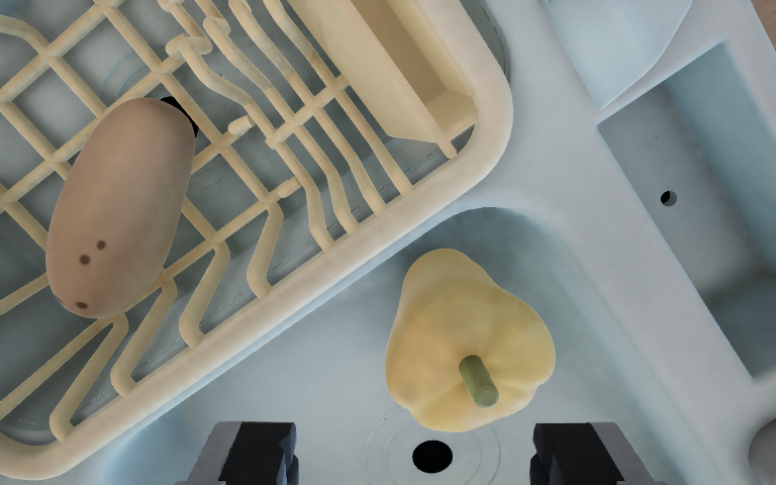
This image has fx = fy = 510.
the brown potato @ 120,186 tip-to-tip length (metres) = 0.07
grip width for the yellow bell pepper @ 466,352 (metres) = 0.05
